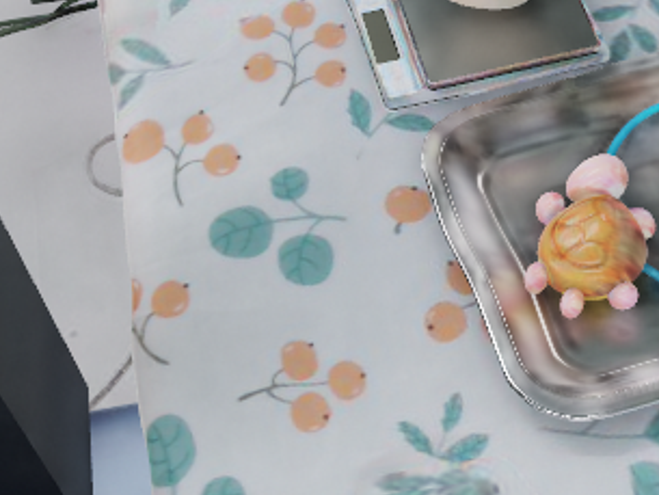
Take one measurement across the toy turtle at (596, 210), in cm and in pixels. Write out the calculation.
True size ≈ 8.1 cm
Opposite edges: (580, 313), (605, 153)
Size in the image = √((605 − 580)² + (313 − 153)²) = 162 px
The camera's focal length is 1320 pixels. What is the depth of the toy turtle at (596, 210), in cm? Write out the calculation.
Distance from the camera = focal length × true size ÷ size in the image = 1320 × 8.1 ÷ 162 = 66.0 cm
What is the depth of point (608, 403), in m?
0.589
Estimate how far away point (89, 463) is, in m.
1.086
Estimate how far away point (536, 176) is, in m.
0.691
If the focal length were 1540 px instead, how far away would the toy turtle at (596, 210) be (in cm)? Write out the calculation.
Distance from the camera = focal length × true size ÷ size in the image = 1540 × 8.1 ÷ 162 = 77.0 cm
